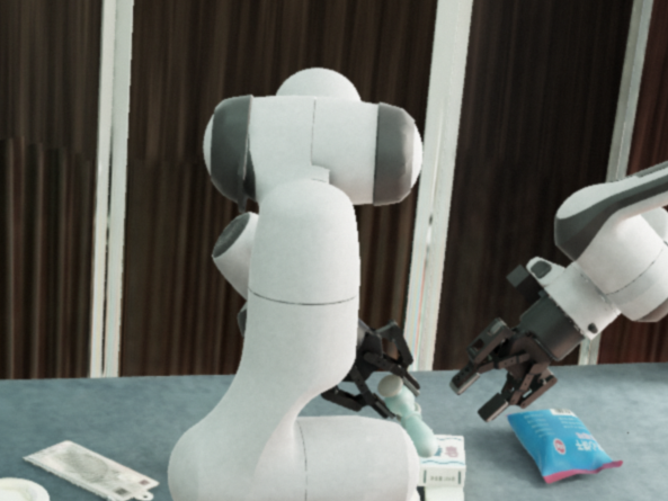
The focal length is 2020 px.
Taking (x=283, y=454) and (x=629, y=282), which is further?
(x=629, y=282)

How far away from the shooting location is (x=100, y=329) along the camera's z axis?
10.438 ft

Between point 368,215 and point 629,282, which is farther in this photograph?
point 368,215

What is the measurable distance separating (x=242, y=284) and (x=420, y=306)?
2.478 feet

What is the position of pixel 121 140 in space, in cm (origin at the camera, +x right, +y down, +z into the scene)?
(-32.3, -16.8, 307.9)

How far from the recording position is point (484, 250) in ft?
10.696

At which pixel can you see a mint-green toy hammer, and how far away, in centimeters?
[392, 385], 257.5 centimeters

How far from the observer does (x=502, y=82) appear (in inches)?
124.48

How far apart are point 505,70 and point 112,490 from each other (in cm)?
94.4

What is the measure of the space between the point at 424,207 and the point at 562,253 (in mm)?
437

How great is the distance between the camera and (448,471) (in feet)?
8.916

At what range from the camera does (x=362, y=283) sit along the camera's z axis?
10.364 ft

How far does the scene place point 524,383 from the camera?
2.545 m

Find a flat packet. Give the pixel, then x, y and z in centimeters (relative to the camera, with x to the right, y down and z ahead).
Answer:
[76,464], at (-35.1, 29.1, 275.4)

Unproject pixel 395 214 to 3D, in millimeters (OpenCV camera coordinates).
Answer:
(96, -56, 3119)

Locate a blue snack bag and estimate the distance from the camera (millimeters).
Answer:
(544,438), 2849 millimeters

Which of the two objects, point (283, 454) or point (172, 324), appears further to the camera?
point (172, 324)

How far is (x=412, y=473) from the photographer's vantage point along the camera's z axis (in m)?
2.042

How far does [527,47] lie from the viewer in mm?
3190

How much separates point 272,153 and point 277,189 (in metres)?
0.044
